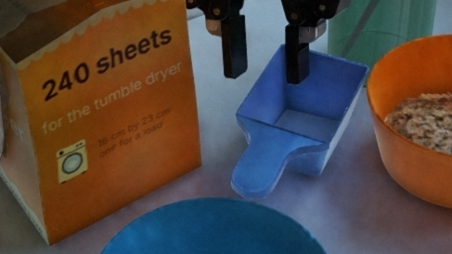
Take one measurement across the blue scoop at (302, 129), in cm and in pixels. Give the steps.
Real size ≈ 6.2 cm
Edge pixels: (245, 98), (334, 147)
Size in the image = √((334 - 245)² + (147 - 98)²) = 102 px
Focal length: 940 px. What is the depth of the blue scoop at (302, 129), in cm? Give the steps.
Distance from the camera = focal length × real size / size in the image = 940 × 6.2 / 102 = 57.1 cm
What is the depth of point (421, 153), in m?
0.528
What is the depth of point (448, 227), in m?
0.541
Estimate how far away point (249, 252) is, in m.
0.507
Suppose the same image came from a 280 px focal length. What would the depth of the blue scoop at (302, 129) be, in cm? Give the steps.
Distance from the camera = focal length × real size / size in the image = 280 × 6.2 / 102 = 17.0 cm
